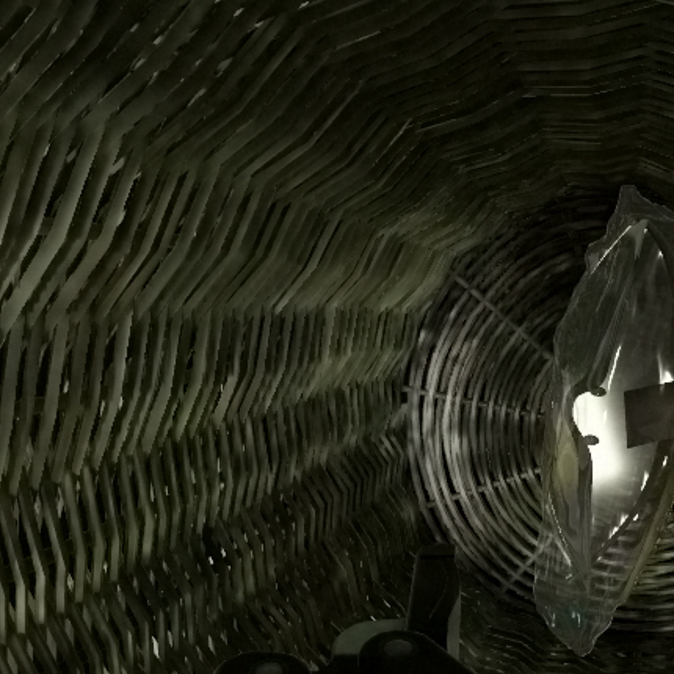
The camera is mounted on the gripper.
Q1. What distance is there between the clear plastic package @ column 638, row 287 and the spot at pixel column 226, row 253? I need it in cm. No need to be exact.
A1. approx. 13 cm

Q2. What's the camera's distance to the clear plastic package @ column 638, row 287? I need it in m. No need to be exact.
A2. approx. 0.23 m

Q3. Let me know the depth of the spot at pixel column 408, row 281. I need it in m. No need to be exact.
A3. approx. 0.26 m

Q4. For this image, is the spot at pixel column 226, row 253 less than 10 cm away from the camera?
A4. no

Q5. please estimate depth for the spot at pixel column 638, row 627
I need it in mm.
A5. approx. 283 mm

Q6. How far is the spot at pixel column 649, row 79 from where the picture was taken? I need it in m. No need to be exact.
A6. approx. 0.18 m

